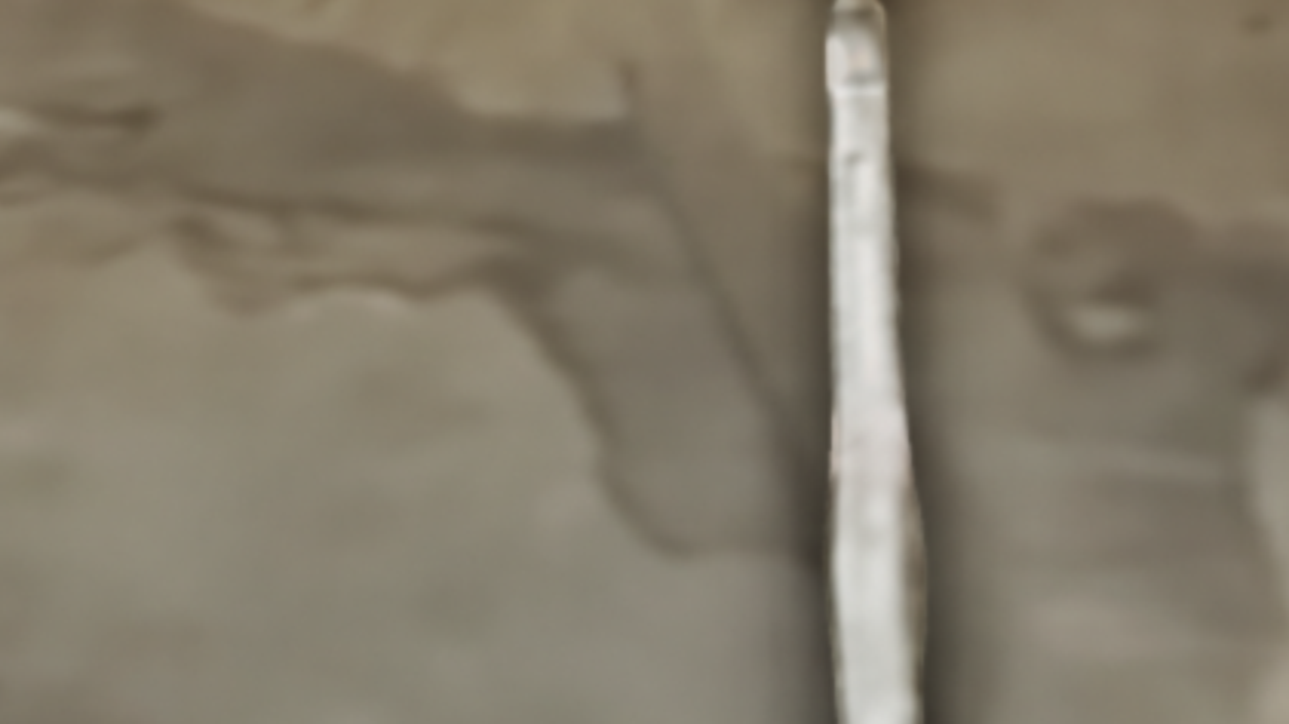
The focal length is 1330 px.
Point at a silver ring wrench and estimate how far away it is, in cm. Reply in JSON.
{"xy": [879, 615], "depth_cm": 13.8}
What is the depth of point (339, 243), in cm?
18.0
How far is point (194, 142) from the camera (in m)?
0.191
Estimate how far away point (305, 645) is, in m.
0.153
